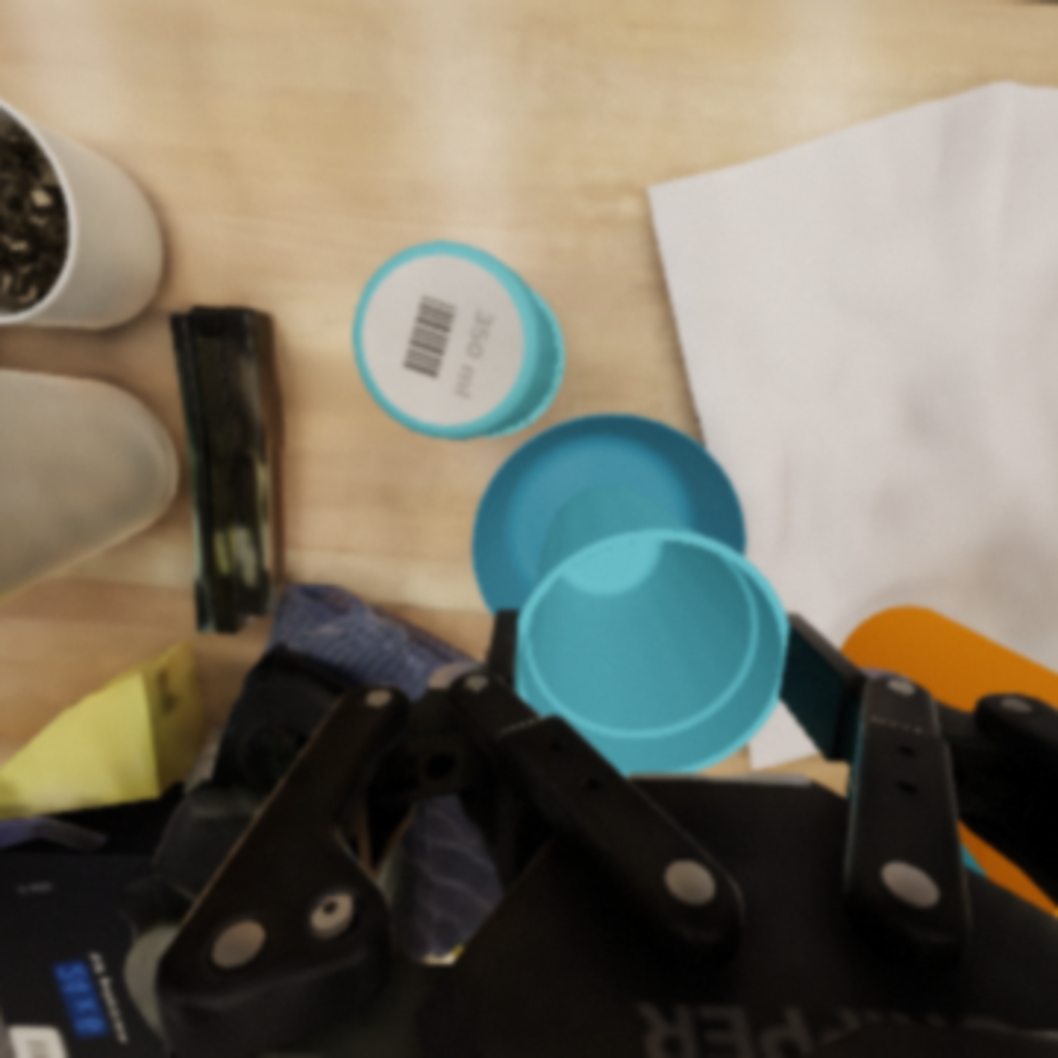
Input: Work out how long the black stapler at (242, 548) is. Report lengths in millimeters. Leave out the unit.
Output: 151
Input: At what distance from the camera does the yellow wedge at (113, 736) appear, in millimeters? Leave out the unit.
Output: 279
Input: how far away is the yellow wedge at (113, 736) from the black stapler at (242, 548)
Report lengths in millimeters. Leave out the unit.
Output: 119
